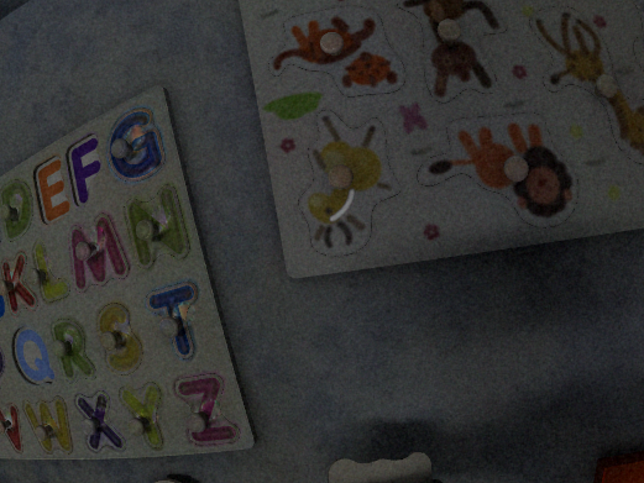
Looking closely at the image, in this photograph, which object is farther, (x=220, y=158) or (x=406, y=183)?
(x=220, y=158)

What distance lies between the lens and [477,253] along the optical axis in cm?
22.1

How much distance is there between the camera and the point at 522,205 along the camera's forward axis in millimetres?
210

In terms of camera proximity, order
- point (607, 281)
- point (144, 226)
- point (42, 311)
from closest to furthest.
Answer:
point (607, 281) < point (144, 226) < point (42, 311)

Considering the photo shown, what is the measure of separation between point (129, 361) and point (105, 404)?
0.041m

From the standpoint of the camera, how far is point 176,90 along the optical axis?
10.09 inches

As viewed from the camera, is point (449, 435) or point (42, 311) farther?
point (42, 311)

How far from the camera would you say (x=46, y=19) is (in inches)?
11.16

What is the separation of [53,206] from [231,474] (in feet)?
0.718

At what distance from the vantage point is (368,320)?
9.14 inches

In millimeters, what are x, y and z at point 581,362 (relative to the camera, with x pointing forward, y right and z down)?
(208, 141, 62)

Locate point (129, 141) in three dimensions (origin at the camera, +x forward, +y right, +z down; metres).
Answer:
(0.256, -0.118, -0.064)

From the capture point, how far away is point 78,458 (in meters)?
0.267

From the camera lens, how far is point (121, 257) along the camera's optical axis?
25.6cm

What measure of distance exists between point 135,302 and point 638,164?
0.299m

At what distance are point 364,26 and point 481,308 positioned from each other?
161 mm

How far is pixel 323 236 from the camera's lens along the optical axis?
0.230 m
